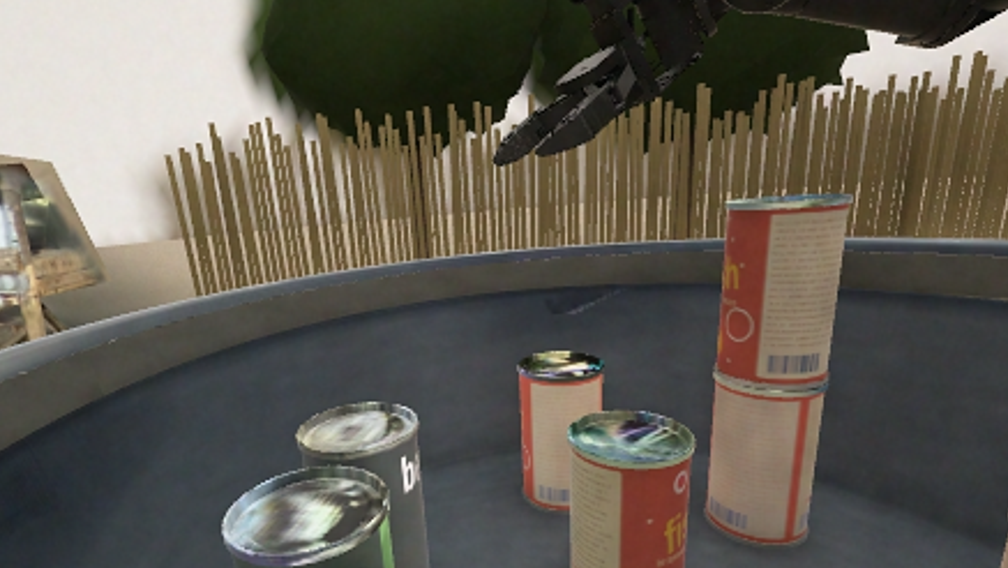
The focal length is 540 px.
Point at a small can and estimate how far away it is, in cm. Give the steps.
Pixel: (757, 292)
Opposite edges: (776, 389), (790, 196)
Span in pixels = √((790 - 776)² + (389 - 196)²) = 194 px
True span ≈ 8.9 cm
Depth = focal length · true span / span in pixels = 540 · 8.9 / 194 = 24.8 cm
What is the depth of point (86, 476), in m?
0.218
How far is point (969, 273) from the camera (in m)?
0.283
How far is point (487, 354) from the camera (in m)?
0.405
